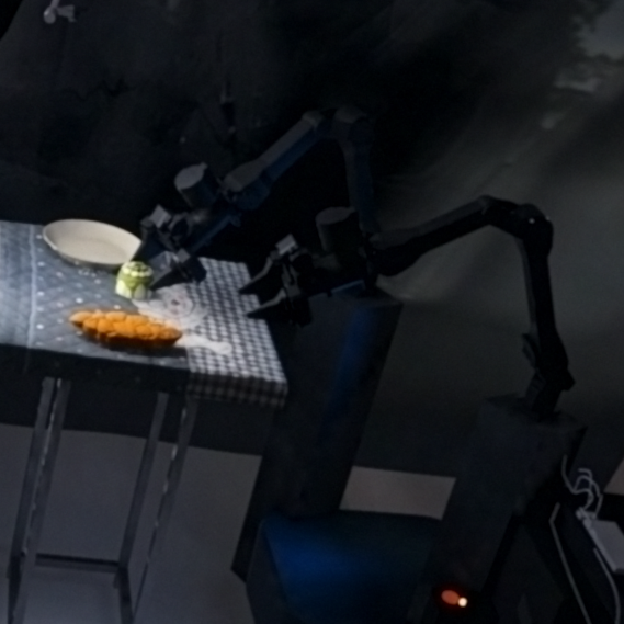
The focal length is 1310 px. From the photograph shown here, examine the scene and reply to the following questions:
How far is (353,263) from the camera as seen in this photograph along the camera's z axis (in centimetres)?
216.6

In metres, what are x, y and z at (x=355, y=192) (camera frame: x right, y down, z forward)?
(0.085, -0.232, 2.574)

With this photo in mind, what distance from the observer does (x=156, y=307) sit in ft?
7.855

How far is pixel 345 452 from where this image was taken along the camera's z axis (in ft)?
9.316

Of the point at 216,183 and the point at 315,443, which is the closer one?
the point at 216,183

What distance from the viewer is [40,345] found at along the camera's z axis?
214.2cm

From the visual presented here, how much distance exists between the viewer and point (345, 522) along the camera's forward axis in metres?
2.883

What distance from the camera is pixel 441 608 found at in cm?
238.1

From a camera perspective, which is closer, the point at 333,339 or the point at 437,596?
the point at 437,596

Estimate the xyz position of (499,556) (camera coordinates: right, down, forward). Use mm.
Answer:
(348, 454, 2427)

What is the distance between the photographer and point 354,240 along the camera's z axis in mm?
2153

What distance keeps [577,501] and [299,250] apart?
28.14 inches

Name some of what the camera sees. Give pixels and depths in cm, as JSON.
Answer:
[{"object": "plate", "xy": [114, 253], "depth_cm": 255.8}, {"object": "orange braided bread", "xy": [122, 332], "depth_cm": 219.1}]

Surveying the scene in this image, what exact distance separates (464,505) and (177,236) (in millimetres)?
733

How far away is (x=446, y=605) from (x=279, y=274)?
2.261 ft

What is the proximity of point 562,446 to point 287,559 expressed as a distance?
652mm

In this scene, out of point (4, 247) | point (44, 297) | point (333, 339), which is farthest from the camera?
point (333, 339)

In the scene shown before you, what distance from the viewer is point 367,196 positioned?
2.587 meters
